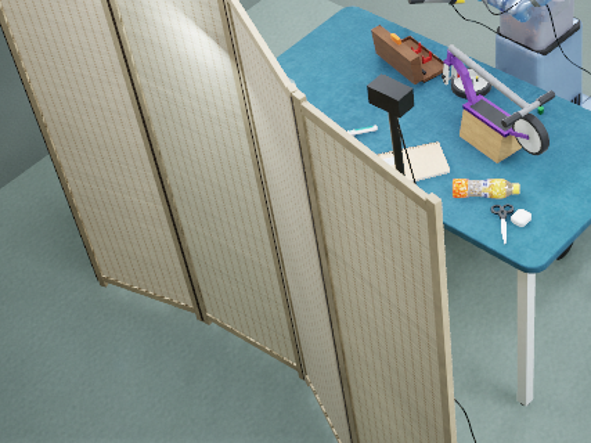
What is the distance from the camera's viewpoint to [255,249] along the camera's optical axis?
155.51 inches

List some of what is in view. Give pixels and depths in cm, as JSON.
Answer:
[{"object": "purple toy vehicle", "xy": [508, 134], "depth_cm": 377.1}, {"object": "drink bottle", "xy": [468, 188], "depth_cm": 372.0}, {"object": "brown case", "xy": [414, 67], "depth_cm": 409.9}]

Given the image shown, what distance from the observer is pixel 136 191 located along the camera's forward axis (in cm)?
419.8

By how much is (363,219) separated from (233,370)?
1763mm

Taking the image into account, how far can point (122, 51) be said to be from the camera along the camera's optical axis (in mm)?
3663

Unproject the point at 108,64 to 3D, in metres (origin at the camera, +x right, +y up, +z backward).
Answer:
(-0.590, 0.496, -3.757)

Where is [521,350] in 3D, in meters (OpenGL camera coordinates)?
(0.743, -0.426, -3.930)

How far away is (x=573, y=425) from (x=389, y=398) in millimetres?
1060

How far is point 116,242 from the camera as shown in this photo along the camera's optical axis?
177.80 inches

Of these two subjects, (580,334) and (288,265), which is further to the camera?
(580,334)

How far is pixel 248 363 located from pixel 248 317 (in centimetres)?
21.0

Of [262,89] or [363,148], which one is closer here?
[363,148]

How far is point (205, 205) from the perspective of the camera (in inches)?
156.66

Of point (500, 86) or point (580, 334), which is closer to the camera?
point (500, 86)

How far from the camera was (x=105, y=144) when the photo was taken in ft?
13.40

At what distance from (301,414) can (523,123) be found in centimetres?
132.8

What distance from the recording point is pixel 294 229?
341.8cm

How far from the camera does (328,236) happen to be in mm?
3032
